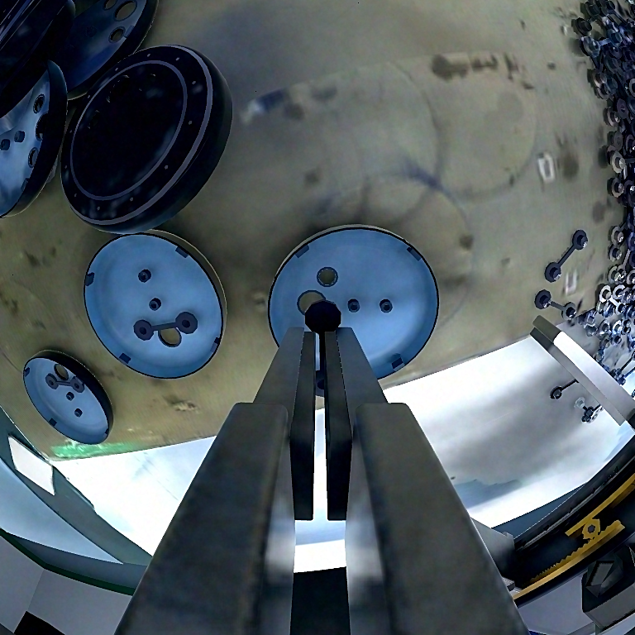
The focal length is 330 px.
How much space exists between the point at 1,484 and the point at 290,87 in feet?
1.743

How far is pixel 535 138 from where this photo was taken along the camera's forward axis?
0.325ft

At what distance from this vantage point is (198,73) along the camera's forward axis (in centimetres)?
6.8

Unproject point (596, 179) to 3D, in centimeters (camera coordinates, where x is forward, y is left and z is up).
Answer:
(10.4, -13.3, 6.6)

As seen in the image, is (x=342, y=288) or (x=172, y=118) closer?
(x=172, y=118)

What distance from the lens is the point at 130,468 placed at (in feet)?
0.635

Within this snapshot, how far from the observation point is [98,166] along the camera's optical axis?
7.5 cm

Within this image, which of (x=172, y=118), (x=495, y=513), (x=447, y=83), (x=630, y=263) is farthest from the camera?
(x=495, y=513)

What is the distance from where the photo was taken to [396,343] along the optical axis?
137 mm

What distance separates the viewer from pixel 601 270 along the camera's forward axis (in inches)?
4.91

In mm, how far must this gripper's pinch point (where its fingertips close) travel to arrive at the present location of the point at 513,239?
100

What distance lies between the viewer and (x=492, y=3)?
0.239 feet

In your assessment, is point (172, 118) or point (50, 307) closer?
point (172, 118)

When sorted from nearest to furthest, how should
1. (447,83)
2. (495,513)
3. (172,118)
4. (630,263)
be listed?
(172,118), (447,83), (630,263), (495,513)

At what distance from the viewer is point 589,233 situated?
0.382 ft

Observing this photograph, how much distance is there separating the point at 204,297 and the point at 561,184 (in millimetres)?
163

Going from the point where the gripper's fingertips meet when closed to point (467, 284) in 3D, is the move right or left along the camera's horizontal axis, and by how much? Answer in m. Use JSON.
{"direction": "right", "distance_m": 0.063}

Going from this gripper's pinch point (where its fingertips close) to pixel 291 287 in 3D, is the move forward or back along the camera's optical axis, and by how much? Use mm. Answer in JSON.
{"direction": "forward", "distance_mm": 35}

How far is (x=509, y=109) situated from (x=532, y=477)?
0.896ft

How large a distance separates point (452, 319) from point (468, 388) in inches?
2.02

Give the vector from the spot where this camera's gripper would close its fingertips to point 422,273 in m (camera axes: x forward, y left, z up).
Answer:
(0.031, -0.040, 0.029)

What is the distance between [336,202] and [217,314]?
0.213 ft

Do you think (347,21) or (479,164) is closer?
(347,21)

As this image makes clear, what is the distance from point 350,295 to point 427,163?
60 mm

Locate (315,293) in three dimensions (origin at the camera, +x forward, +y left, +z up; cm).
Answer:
(12.9, 0.1, 1.0)

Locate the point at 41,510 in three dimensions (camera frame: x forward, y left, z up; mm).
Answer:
(256, 354, -248)

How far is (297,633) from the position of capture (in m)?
0.293
